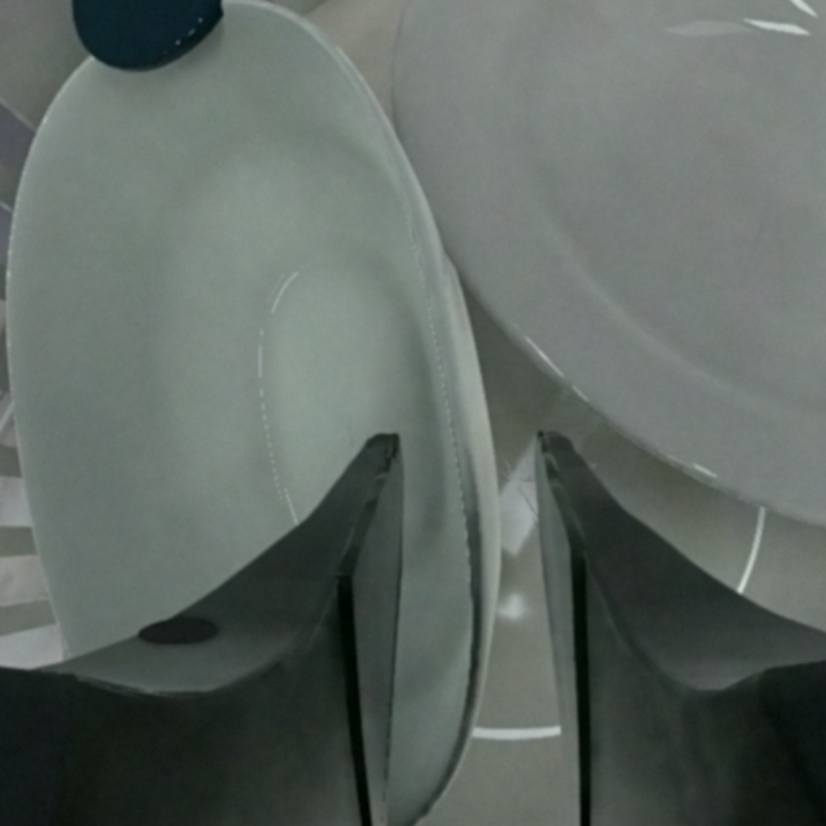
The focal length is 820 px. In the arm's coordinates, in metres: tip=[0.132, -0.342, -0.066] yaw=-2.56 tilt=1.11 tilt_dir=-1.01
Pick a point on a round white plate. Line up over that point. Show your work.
Round white plate: at (630, 237)
Spot straight below the gripper: (468, 430)
Error right in the picture: about 0.040 m
Error up in the picture: about 0.046 m
Picture right, in the arm's axes = (cos(yaw), sin(yaw)) = (cos(-2.56), sin(-2.56)) = (-0.836, -0.549)
Picture up, in the arm's axes = (-sin(yaw), cos(yaw)) = (0.549, -0.836)
Move = error right * picture right + error up * picture up = 0.040 * (-0.836, -0.549) + 0.046 * (0.549, -0.836) = (-0.008, -0.060) m
Goal = tip + move = (0.132, -0.342) + (-0.008, -0.060) = (0.124, -0.402) m
Distance to move = sqrt((-0.008)^2 + (-0.060)^2) = 0.061 m
Lined up before moving (within 0.02 m)? 0.061 >= 0.02, so no
